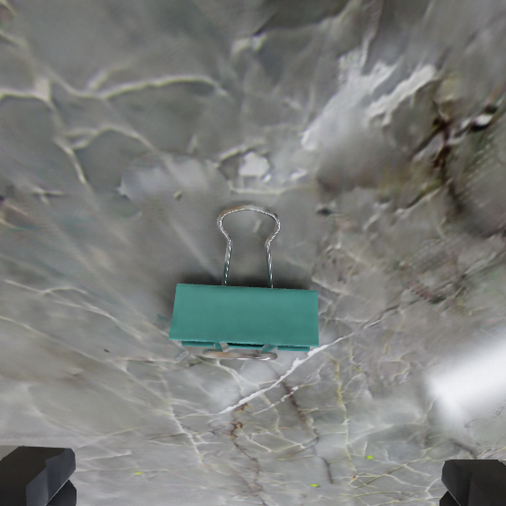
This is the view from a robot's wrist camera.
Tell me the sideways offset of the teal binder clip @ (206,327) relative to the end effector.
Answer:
1.8 centimetres to the left
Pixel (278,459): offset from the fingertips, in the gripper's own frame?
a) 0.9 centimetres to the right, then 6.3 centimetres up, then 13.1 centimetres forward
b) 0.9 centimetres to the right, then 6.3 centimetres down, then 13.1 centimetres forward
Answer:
b
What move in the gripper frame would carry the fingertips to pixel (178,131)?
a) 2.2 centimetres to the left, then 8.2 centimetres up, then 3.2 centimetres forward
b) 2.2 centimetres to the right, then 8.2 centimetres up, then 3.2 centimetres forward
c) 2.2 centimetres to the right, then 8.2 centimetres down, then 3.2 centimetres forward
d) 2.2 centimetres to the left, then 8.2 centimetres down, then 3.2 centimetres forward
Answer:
a
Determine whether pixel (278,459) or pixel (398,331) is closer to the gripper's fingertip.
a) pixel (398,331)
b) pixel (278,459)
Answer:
a
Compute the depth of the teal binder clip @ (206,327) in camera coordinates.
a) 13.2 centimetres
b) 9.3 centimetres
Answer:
a
